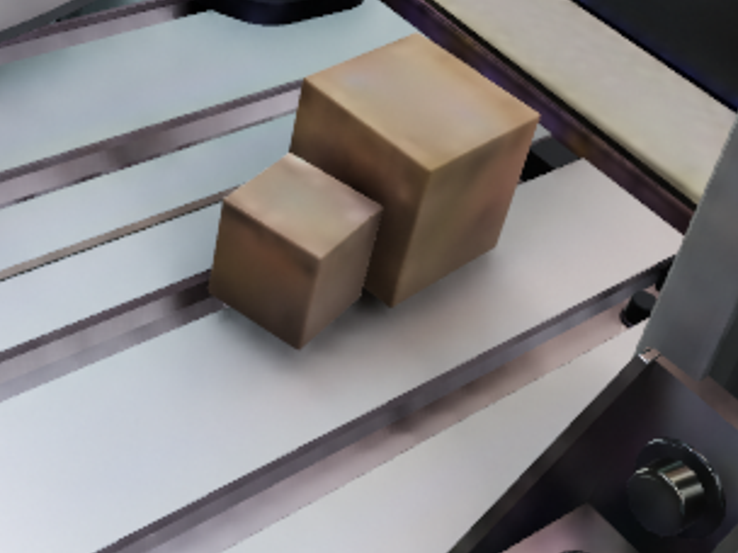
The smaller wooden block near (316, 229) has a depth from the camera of 212 mm.
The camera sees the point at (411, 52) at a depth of 238 mm.
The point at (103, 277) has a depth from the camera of 226 mm.
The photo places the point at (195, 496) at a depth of 197 mm.
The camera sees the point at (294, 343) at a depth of 221 mm.
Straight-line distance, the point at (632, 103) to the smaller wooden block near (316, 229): 112 mm.
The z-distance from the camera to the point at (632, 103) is 296 mm.
